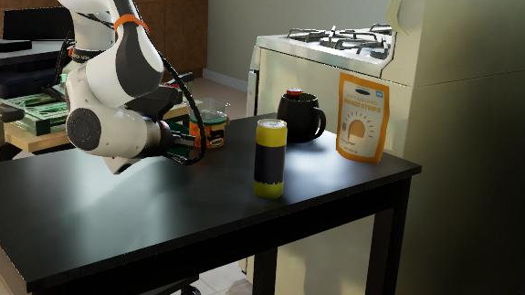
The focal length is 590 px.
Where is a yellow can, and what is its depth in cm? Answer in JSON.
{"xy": [273, 162], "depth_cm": 110.6}
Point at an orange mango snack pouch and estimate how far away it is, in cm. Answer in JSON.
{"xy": [365, 131], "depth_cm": 132.1}
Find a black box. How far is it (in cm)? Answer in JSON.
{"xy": [5, 47], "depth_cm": 178.3}
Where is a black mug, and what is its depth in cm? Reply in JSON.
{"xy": [305, 123], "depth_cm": 142.1}
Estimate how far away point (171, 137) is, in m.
1.151
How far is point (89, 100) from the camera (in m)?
0.992
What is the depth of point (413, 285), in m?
1.710
